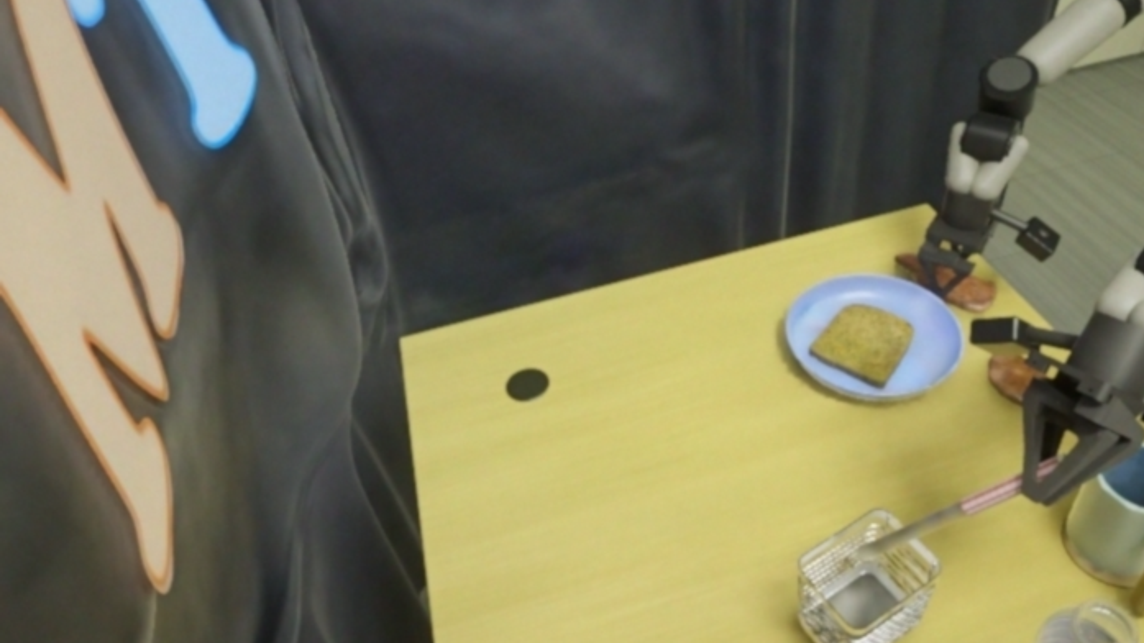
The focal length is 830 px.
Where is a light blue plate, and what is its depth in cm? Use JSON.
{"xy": [933, 350], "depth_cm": 101.8}
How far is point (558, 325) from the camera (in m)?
1.116
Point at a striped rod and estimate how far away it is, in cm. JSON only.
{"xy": [1003, 489], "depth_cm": 63.4}
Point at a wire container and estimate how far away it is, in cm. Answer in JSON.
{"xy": [854, 622], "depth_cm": 77.3}
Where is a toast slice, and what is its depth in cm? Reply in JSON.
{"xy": [872, 338], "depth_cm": 102.3}
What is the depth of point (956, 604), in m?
0.782
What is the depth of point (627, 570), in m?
0.836
